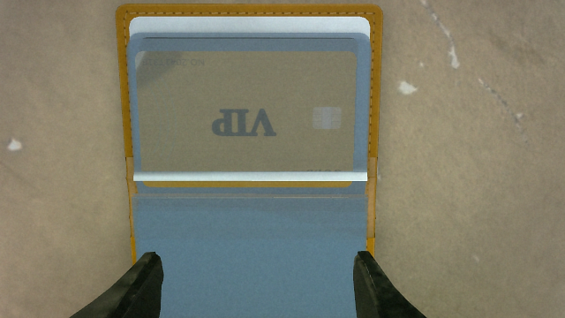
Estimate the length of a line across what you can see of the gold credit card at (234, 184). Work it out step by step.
Real span ≈ 8.4 cm
Edge pixels: (144, 184), (351, 184)
Span in the image = 351 - 144 = 207 px
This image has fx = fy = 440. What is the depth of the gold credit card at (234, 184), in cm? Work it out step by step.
Depth = focal length * real span / span in the image = 440 * 8.4 / 207 = 17.9 cm
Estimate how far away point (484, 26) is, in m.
0.18
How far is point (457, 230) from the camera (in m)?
0.19
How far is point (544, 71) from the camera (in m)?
0.18
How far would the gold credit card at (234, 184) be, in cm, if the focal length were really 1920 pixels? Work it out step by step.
Depth = focal length * real span / span in the image = 1920 * 8.4 / 207 = 77.9 cm
